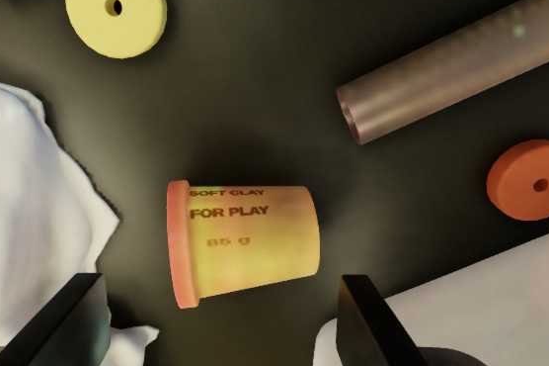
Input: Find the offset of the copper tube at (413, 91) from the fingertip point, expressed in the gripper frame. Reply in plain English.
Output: That's 2.6 inches to the right, 2.2 inches up and 1.9 inches forward.
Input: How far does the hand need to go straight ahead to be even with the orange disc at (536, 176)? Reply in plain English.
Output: Estimated 2.7 inches.
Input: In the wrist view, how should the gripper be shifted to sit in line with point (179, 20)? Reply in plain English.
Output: It needs 0.8 inches to the left and 3.2 inches up.
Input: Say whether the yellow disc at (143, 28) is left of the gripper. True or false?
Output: True.
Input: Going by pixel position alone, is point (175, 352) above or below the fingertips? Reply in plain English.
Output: Point (175, 352) appears below the fingertips in the photo.
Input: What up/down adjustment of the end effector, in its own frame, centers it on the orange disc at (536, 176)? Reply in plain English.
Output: 0.8 inches up relative to the gripper axis.
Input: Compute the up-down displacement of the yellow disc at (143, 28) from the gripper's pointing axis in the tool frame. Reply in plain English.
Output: The yellow disc at (143, 28) is 3.1 inches up.
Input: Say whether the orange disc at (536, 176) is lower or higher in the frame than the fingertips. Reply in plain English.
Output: The orange disc at (536, 176) is higher in the frame.
